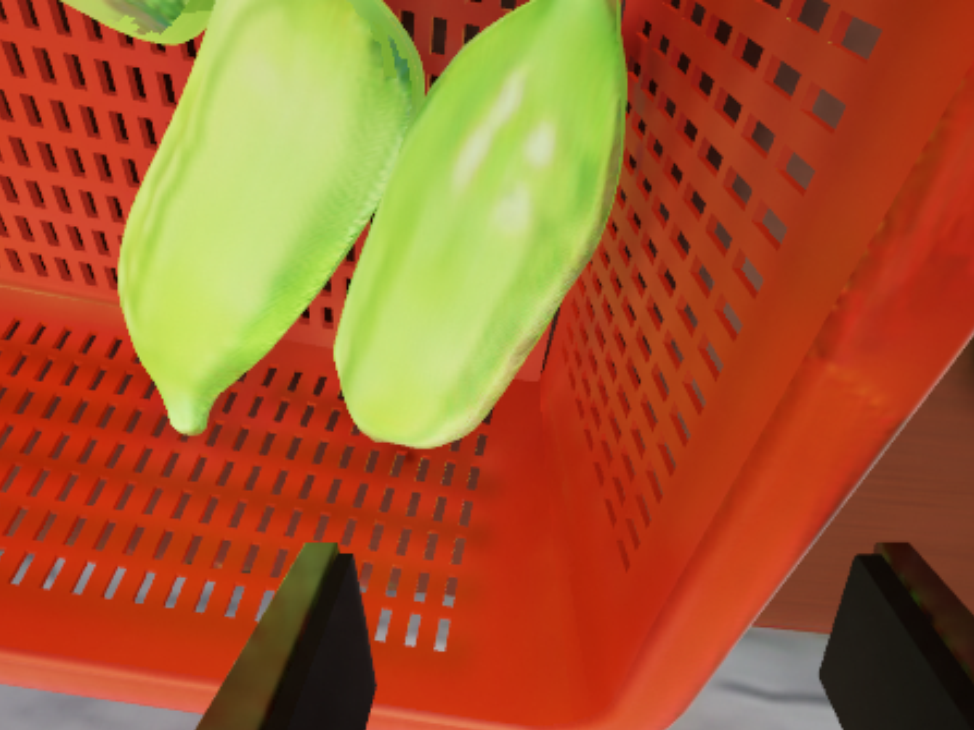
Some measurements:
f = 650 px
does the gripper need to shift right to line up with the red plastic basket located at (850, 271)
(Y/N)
Y
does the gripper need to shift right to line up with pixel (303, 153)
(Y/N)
N
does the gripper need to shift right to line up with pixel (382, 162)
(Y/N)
N
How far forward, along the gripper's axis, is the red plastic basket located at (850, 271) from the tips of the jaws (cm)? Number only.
1.0
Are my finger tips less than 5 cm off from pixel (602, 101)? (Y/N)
N
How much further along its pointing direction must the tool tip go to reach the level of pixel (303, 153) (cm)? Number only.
7.1
